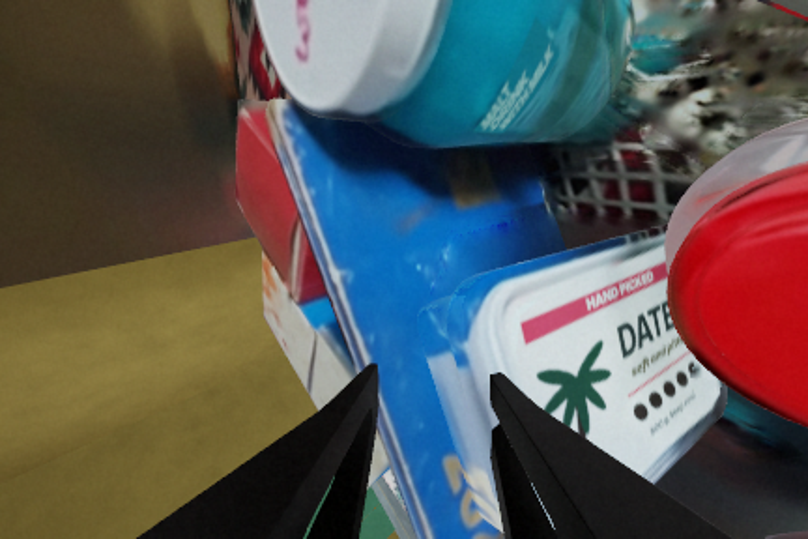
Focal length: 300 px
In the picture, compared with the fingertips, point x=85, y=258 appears higher.
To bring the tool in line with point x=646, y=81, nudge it right.
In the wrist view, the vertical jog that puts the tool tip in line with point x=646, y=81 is 0.11 m up.
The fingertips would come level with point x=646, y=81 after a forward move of 0.11 m.
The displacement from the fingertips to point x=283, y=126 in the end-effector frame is 0.05 m left, 0.08 m up and 0.03 m forward.
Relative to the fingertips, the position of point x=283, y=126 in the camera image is higher.
